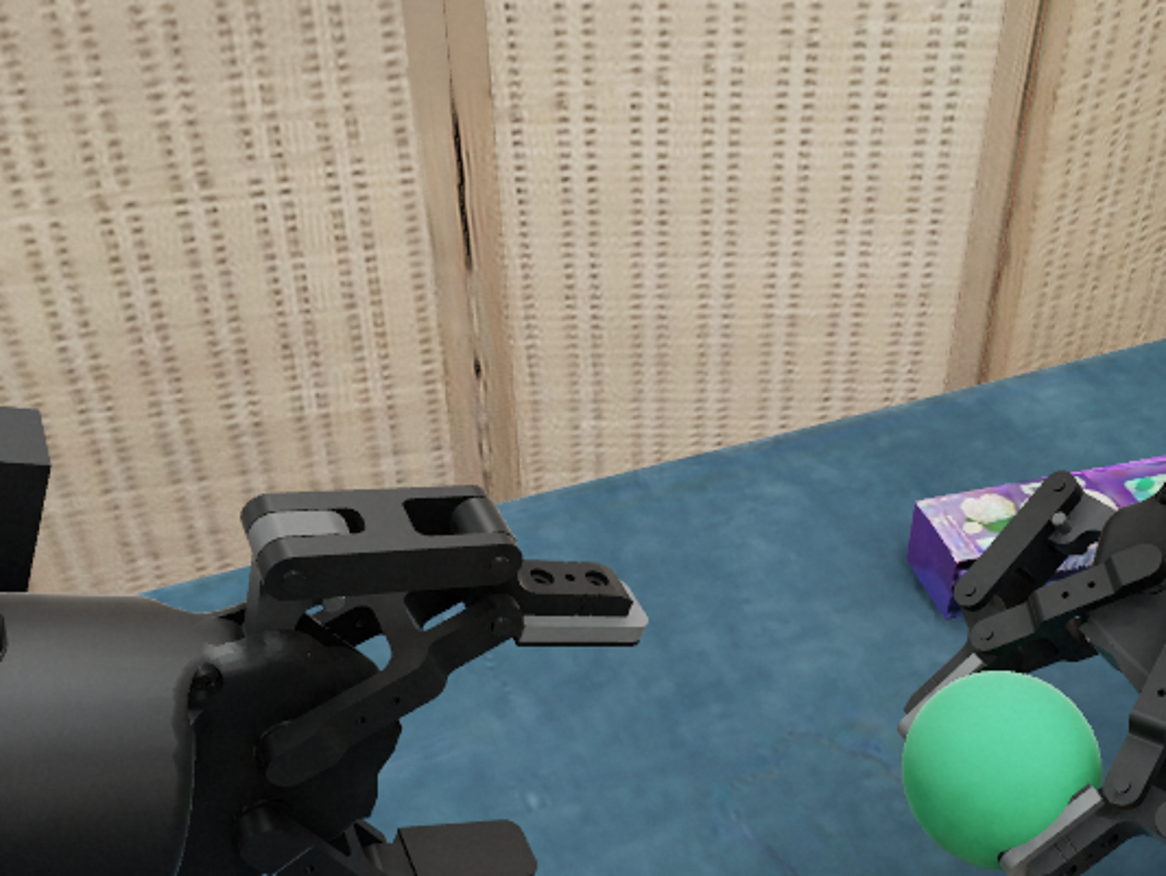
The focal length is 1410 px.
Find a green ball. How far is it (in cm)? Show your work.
Location: (1003, 787)
Edge pixels: (919, 821), (1068, 699)
Size in the image = √((1068 − 919)² + (821 − 699)²) = 193 px
Real size ≈ 6.1 cm
Distance from the camera = focal length × real size ÷ size in the image = 1410 × 6.1 ÷ 193 = 44.6 cm
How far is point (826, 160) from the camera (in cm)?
125.6
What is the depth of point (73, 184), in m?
1.190
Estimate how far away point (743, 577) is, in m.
0.810
